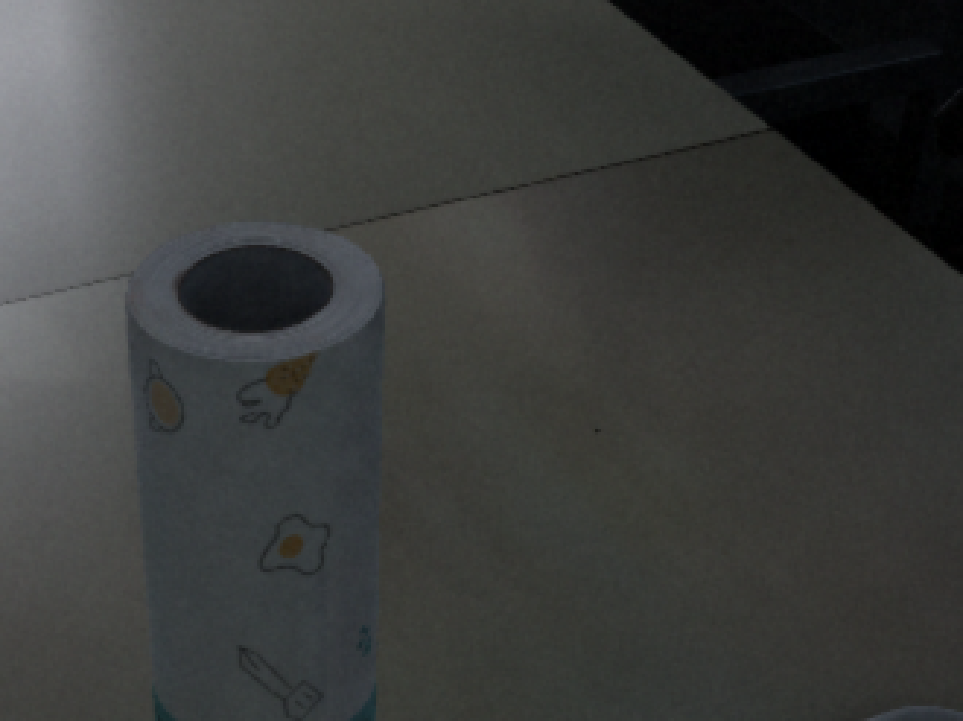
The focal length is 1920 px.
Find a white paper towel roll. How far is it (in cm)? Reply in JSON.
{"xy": [249, 699], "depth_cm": 64.6}
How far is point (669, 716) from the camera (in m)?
0.779
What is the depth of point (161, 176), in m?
1.141
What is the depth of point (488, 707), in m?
0.786
